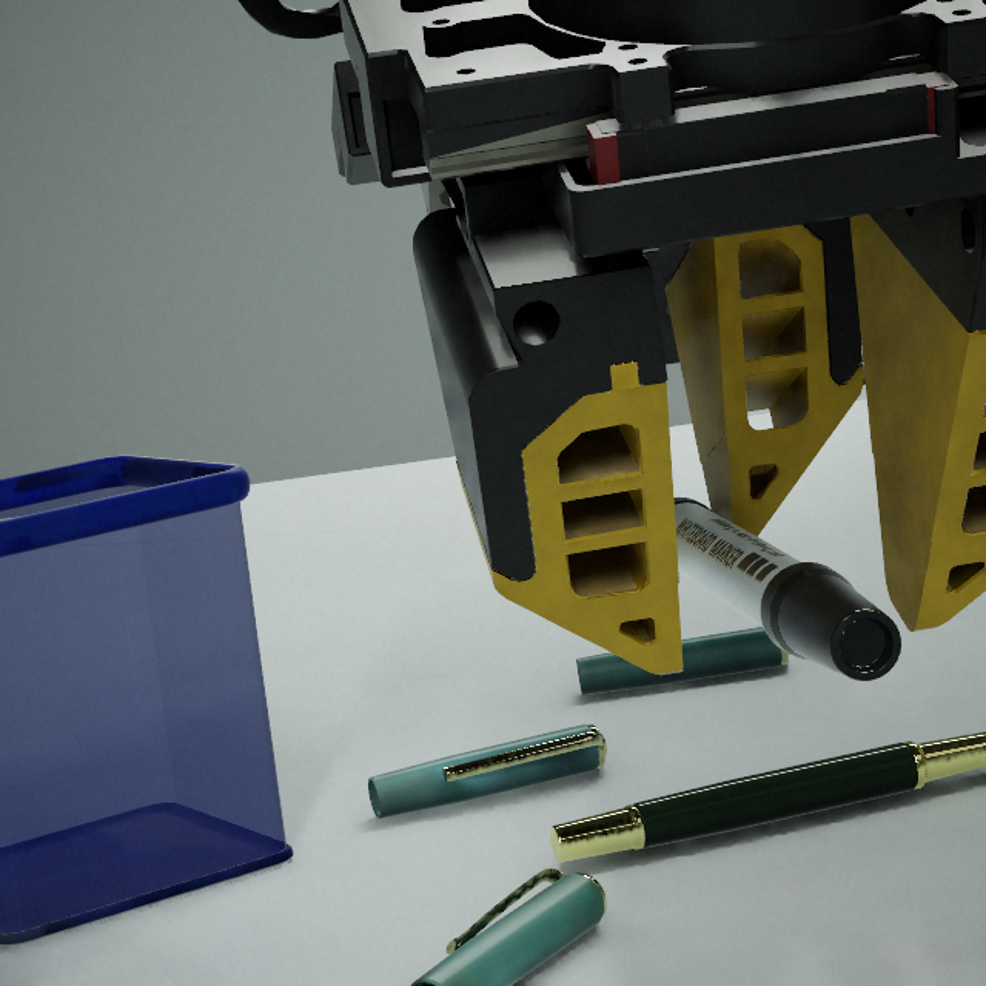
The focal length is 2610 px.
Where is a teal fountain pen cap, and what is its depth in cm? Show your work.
Location: (581, 752)
Edges: (369, 799), (605, 743)
Apparent size = sqrt((605 - 369)^2 + (799 - 743)^2) = 243 px
Actual size ≈ 6.3 cm
Depth = focal length * actual size / apparent size = 2610 * 6.3 / 243 = 67.7 cm
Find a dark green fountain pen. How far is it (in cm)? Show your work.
Location: (721, 808)
Edges: (764, 771), (775, 820)
Apparent size = sqrt((775 - 764)^2 + (820 - 771)^2) = 50 px
Actual size ≈ 1.2 cm
Depth = focal length * actual size / apparent size = 2610 * 1.2 / 50 = 62.6 cm
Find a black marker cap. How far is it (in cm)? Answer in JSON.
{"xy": [809, 617], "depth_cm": 36.0}
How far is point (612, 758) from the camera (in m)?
0.70
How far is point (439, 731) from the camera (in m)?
0.76
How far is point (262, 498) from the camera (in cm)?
129.6
